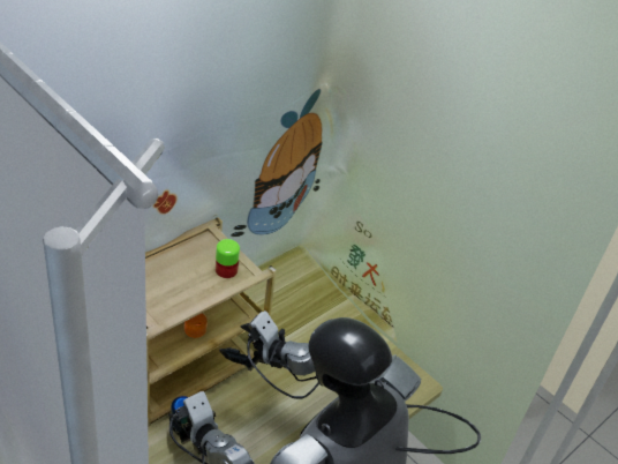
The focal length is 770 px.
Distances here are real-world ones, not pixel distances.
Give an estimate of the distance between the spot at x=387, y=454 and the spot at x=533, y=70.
77 cm
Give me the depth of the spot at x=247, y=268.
176 cm
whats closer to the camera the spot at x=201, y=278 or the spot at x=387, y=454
The spot at x=387, y=454
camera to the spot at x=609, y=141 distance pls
141 cm
